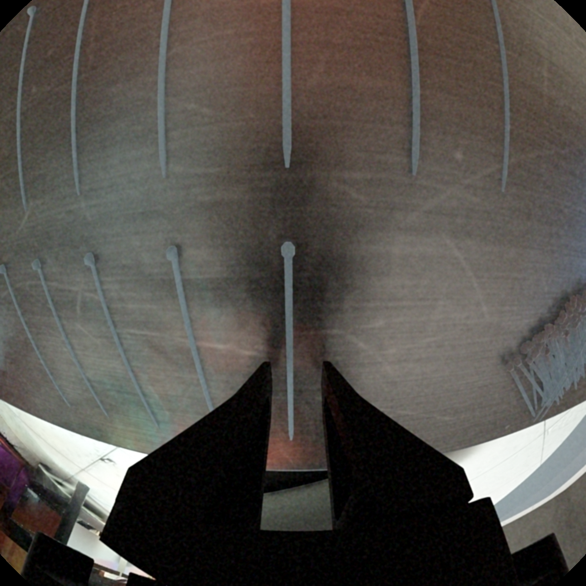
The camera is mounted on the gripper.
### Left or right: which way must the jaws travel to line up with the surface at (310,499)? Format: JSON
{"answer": "right"}

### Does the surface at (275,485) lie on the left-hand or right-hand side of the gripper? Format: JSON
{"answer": "left"}

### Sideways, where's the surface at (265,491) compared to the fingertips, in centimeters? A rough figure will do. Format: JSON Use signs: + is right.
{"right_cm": -3}

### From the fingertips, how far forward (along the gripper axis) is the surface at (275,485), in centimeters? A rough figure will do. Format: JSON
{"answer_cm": 4}

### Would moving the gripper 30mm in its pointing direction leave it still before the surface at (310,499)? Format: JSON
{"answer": false}

